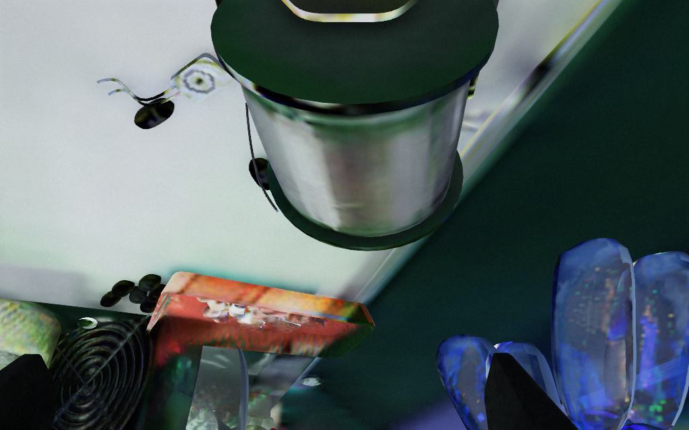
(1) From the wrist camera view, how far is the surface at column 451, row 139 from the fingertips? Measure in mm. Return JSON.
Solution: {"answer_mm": 79}
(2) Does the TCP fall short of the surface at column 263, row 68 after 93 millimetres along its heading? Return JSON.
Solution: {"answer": false}
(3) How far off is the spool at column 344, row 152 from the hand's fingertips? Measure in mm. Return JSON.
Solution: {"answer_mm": 54}
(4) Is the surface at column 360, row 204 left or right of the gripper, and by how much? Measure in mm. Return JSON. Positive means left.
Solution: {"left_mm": -20}
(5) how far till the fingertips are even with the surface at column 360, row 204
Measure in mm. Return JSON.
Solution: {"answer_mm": 58}
